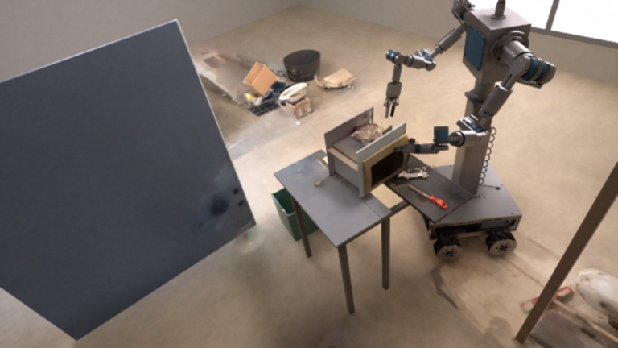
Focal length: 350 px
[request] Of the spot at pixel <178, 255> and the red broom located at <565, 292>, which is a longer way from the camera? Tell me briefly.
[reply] The spot at pixel <178, 255>, I'd say.
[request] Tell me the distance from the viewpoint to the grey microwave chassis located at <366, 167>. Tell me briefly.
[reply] About 1.76 m.
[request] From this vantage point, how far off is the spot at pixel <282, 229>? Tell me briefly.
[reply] Somewhere near 2.86 m.
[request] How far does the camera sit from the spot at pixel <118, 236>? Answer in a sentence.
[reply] It's about 2.22 m away.
